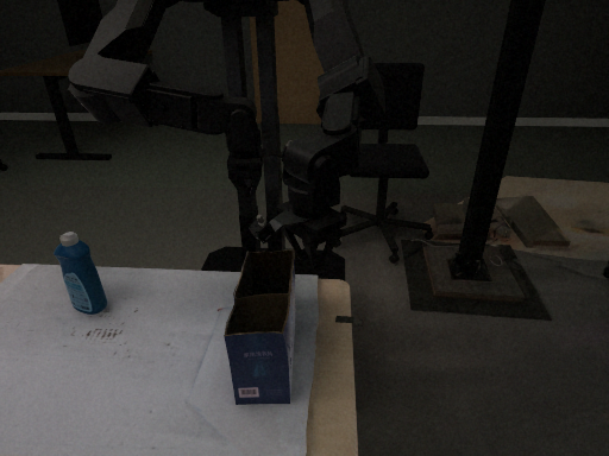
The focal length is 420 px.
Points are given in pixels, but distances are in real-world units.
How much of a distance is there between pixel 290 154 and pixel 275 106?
71.0cm

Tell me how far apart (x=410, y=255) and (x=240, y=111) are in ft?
5.53

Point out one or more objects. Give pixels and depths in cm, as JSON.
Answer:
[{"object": "blue plastic bottle", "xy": [94, 298], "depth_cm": 89.9}, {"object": "blue open cardboard box", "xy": [248, 336], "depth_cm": 64.2}]

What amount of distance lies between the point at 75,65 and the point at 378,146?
5.685 feet

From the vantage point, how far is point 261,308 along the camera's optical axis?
73.5cm

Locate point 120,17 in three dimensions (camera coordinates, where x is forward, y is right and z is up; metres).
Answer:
(0.912, -0.401, 0.460)

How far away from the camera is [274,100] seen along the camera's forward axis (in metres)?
1.23

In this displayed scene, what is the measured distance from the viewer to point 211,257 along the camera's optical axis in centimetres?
184.0

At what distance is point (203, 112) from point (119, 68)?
0.20m

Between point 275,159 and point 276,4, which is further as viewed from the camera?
point 275,159

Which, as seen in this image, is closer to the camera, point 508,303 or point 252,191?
point 252,191

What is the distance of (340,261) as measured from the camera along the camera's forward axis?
1798 millimetres

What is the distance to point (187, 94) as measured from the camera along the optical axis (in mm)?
795

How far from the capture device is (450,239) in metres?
2.42

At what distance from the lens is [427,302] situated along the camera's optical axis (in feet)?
6.37

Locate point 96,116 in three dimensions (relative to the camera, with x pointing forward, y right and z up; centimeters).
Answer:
(88.6, -43.9, 23.5)

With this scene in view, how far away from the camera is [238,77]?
120.5cm

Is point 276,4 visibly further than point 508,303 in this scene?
No
